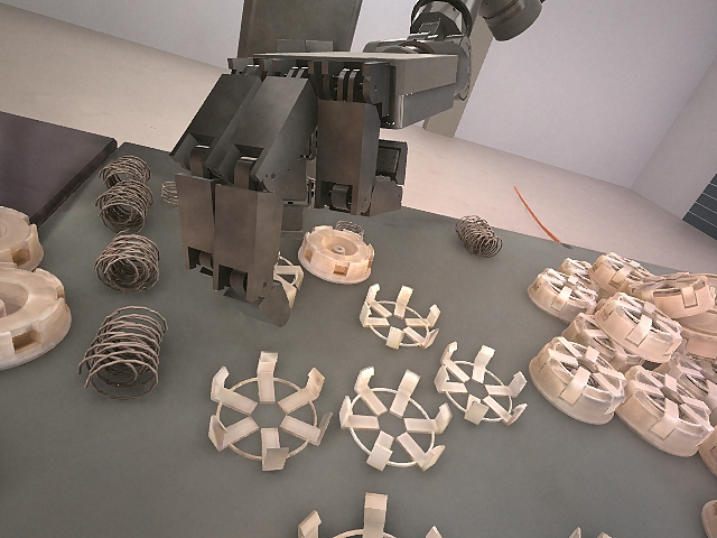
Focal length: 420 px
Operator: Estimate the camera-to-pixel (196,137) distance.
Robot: Approximately 8.2 in
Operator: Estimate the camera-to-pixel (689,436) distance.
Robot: Approximately 10.7 in
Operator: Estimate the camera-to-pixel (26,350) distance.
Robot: Approximately 8.0 in
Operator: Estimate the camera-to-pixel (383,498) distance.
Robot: Approximately 6.9 in
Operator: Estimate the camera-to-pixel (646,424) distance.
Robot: Approximately 11.1 in
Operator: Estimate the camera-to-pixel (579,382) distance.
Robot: Approximately 10.8 in
